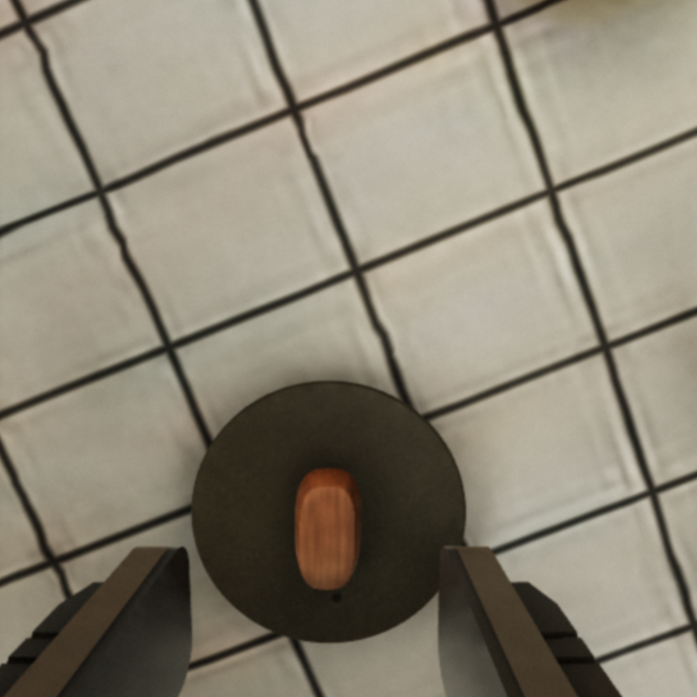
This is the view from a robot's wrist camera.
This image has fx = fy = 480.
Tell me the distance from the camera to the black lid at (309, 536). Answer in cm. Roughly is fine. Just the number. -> 9
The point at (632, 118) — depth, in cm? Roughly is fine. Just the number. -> 11
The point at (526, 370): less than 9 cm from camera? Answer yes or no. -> No
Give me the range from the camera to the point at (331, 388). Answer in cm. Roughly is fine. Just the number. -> 10
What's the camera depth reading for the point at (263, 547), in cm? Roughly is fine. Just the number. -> 10
